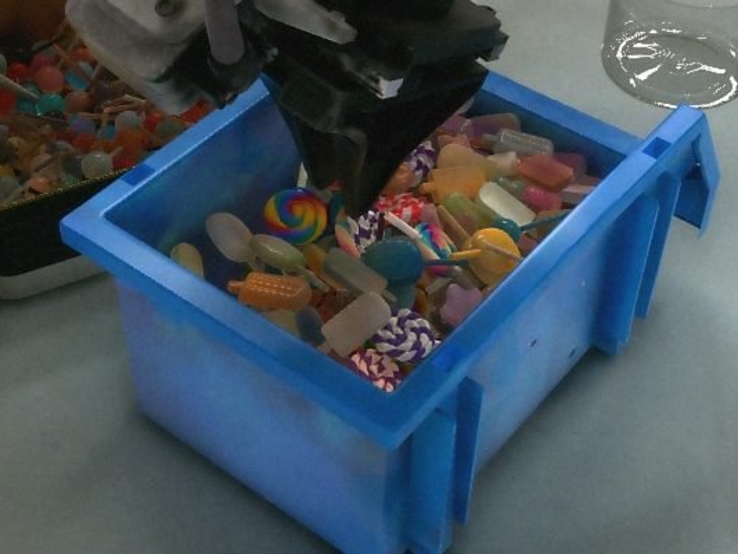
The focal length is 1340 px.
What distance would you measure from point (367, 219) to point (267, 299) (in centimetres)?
7.2

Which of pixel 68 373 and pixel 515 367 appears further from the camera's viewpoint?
pixel 68 373

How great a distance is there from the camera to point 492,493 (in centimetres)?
53.2

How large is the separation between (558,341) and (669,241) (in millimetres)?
120

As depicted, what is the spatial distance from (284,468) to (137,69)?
0.183 m

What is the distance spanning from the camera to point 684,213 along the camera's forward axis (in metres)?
0.609

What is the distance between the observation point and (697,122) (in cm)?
51.9

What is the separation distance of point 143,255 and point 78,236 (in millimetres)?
26

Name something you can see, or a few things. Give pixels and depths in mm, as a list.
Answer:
- ice lolly (508, 140): 601 mm

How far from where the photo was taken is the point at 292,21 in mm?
397

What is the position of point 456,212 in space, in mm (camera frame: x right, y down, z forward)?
(37, -27, 562)

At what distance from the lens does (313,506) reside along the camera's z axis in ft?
1.649

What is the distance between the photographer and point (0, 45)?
27.85 inches

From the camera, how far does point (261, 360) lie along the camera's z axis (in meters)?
0.438

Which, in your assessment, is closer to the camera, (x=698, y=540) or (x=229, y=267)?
(x=698, y=540)

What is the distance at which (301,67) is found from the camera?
1.376ft

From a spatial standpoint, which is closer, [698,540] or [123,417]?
[698,540]

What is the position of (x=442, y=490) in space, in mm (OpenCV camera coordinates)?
(25, 74, 465)
